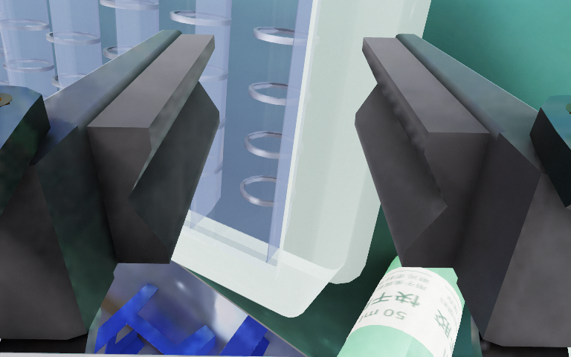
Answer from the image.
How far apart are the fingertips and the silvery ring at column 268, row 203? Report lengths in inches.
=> It's 3.9 in.
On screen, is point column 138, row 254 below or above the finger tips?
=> In the shot, point column 138, row 254 is below the finger tips.
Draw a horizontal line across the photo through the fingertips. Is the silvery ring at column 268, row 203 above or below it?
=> The silvery ring at column 268, row 203 appears below the fingertips in the photo.
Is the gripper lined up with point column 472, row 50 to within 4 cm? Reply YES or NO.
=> NO
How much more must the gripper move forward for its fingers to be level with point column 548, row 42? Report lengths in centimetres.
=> Estimated 5.2 cm.
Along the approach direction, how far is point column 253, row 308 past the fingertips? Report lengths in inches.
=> 3.5 in or so.
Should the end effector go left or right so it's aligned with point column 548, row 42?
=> Right, that's it.
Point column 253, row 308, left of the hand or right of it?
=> Pretty sure it's left.
